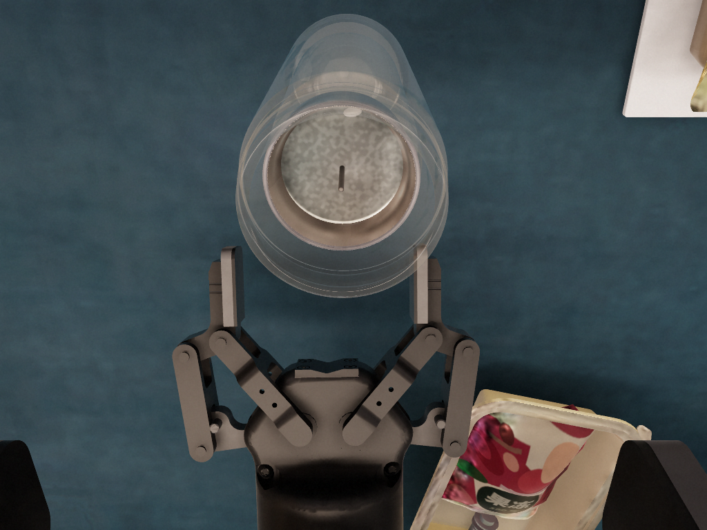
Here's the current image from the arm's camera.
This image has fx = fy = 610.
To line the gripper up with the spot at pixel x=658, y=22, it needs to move 16.3 cm to the right.
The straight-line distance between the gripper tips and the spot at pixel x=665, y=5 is 32.0 cm.
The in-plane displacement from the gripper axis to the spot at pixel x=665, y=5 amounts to 16.5 cm to the right and 4.1 cm up.
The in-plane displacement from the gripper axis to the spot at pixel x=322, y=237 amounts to 0.6 cm to the left and 1.9 cm down.
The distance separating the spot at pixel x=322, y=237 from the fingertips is 12.1 cm.
